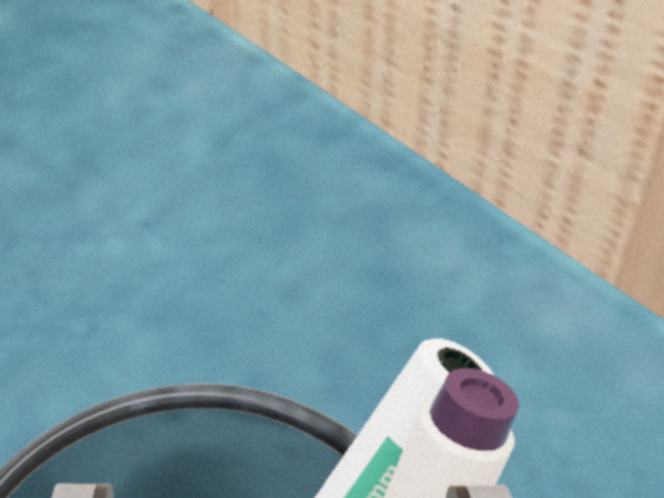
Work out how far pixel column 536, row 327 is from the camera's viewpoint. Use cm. 33.1
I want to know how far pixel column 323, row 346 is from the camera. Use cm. 32.6
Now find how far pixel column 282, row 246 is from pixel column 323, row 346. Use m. 0.044
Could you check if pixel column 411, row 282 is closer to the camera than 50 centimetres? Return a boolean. true
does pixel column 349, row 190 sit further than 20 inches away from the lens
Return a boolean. false
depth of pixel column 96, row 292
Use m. 0.340
